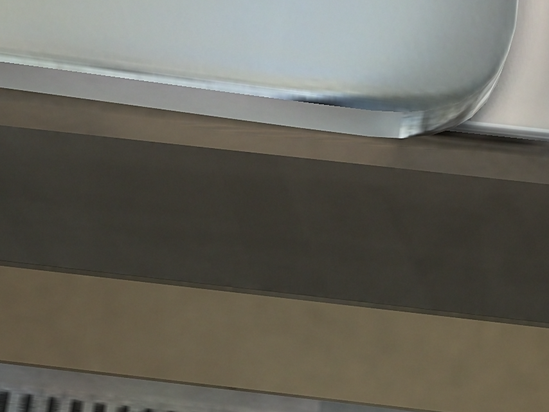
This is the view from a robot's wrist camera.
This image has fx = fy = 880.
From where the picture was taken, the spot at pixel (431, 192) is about 93.7 cm away.
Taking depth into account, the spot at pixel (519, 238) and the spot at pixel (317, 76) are 72.1 cm apart.
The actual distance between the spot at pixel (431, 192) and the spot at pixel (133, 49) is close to 71.6 cm.
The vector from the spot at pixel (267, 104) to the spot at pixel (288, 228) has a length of 67.4 cm.
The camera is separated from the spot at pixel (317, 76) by 24.9 cm.
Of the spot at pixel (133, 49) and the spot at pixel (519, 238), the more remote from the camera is the spot at pixel (519, 238).
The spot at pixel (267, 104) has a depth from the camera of 25.5 cm.
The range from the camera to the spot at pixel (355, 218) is 93.0 cm.
